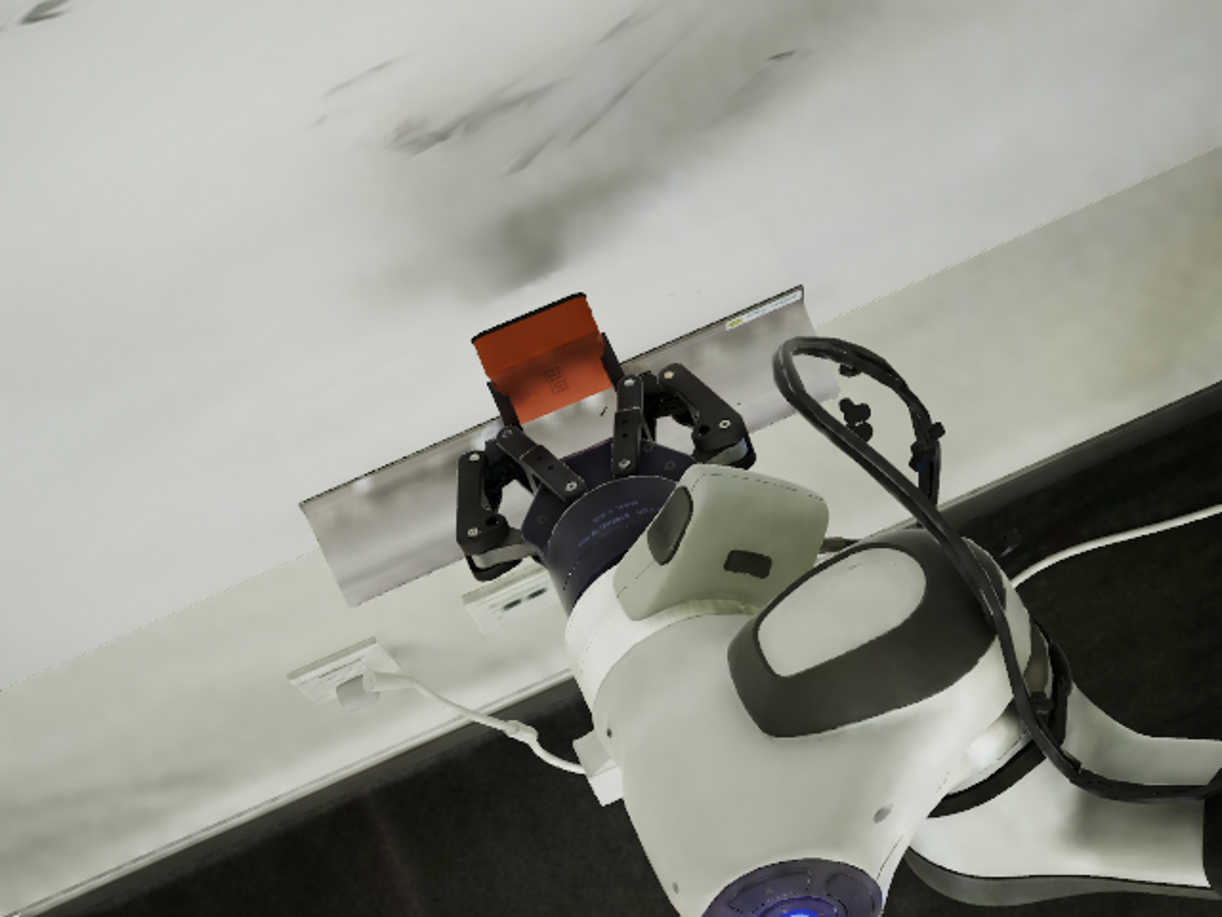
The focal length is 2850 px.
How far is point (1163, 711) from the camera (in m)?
2.483
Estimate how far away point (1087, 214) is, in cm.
180.9
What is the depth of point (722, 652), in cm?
114.3
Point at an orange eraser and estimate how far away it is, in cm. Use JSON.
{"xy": [518, 358], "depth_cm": 129.2}
